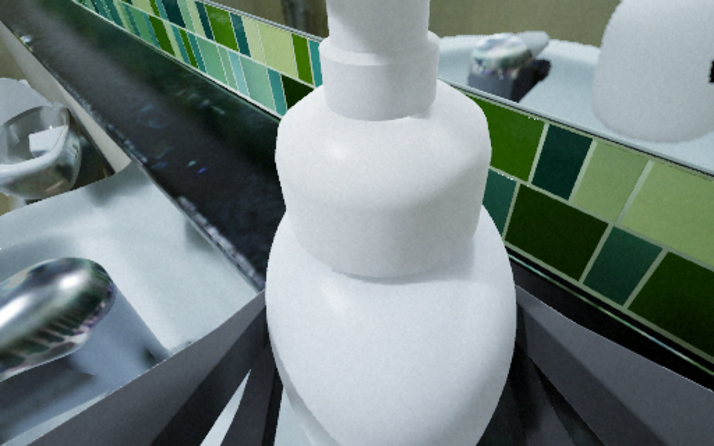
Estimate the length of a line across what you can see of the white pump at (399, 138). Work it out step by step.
True size ≈ 3.7 cm
Edge pixels: (277, 138), (489, 138)
Size in pixels = 489 - 277 = 212 px
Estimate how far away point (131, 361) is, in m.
0.243
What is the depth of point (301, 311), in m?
0.078
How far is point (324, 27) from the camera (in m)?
0.261
